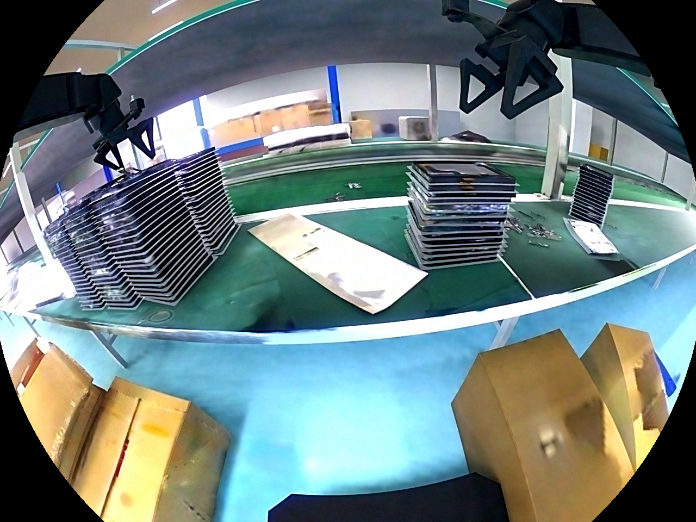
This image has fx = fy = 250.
From the viewpoint of this photo, pixel (303, 259) is 357 mm away.
As the crow flies, the beige sheet @ (373, 283) to the brown cardboard box @ (150, 436) is 844 mm.
In this photo, of the brown cardboard box @ (150, 436) and the beige sheet @ (373, 283), the one closer to the camera is the beige sheet.
